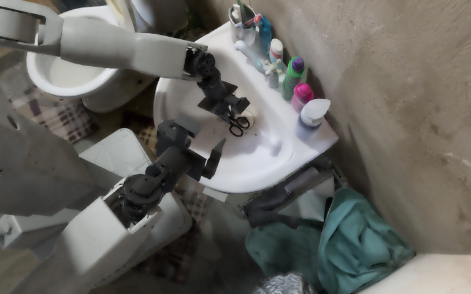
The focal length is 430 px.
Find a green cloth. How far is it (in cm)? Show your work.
Location: (347, 236)
Edges: (318, 278), (381, 217)
Apparent span = √((381 - 318)² + (278 - 217)²) = 88 px
Physical span ≈ 23.1 cm
Depth = focal length × physical span / apparent span = 430 × 23.1 / 88 = 112.9 cm
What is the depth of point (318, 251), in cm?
117.5
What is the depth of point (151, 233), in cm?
169.1
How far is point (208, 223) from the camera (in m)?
1.94
